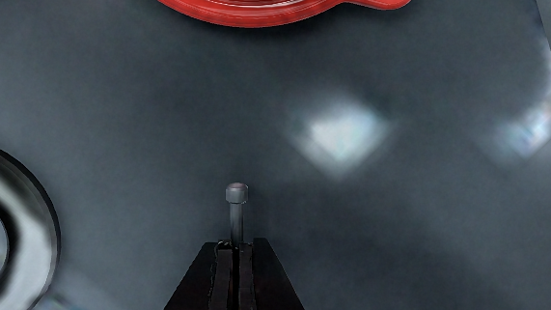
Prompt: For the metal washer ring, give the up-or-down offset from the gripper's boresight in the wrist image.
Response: Up by 0.4 inches.

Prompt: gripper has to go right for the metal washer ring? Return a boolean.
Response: False

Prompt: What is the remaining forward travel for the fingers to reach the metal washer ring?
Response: 0.4 inches.

